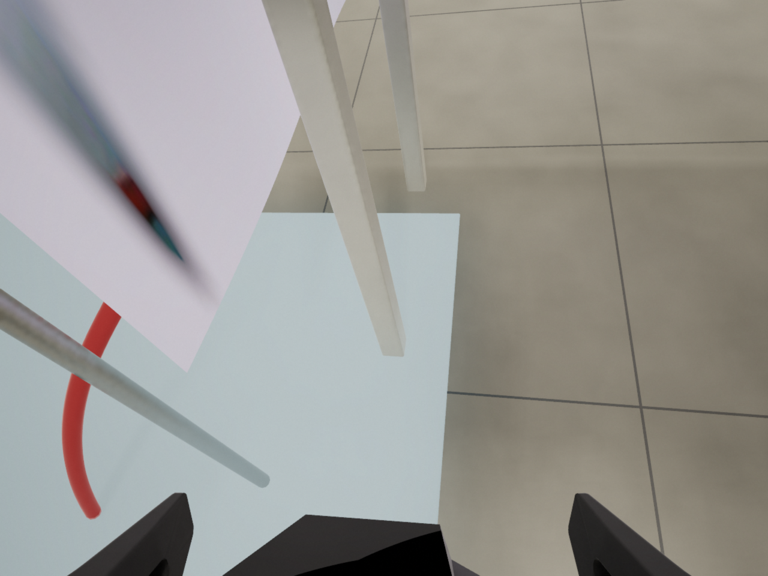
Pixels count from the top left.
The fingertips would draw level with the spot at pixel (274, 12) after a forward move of 335 mm.
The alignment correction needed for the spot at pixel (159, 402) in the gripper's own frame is 231 mm to the left and 209 mm down.
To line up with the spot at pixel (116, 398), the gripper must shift left.
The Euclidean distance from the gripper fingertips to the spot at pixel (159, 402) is 447 mm.
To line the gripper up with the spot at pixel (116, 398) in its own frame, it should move 248 mm to the left and 174 mm down.
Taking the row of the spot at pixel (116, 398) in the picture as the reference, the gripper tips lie below it.
